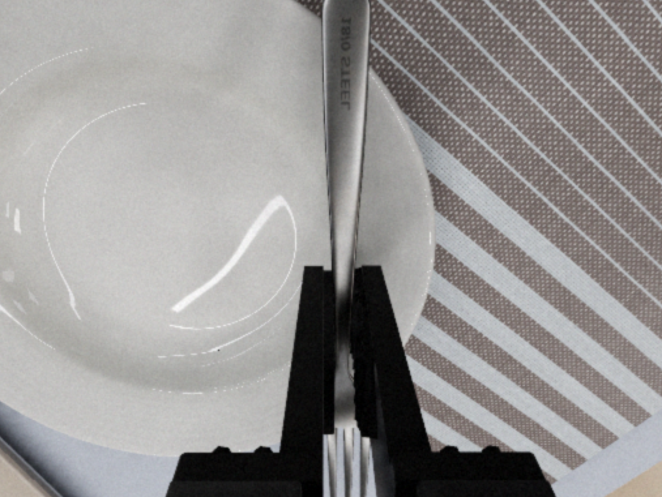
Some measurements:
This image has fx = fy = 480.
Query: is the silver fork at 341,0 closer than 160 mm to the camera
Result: yes
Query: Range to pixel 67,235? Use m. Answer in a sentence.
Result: The camera is separated from pixel 67,235 by 0.206 m.
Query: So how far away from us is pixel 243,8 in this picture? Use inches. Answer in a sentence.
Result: Pixel 243,8 is at a depth of 5.7 in.
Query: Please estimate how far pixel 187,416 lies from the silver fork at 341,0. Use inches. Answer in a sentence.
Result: In the real scene, pixel 187,416 and the silver fork at 341,0 are separated by 7.4 in, point to point.
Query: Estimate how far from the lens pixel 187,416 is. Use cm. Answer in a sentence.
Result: Pixel 187,416 has a depth from the camera of 22.7 cm.
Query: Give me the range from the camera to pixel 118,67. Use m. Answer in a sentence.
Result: The estimated depth of pixel 118,67 from the camera is 0.163 m.
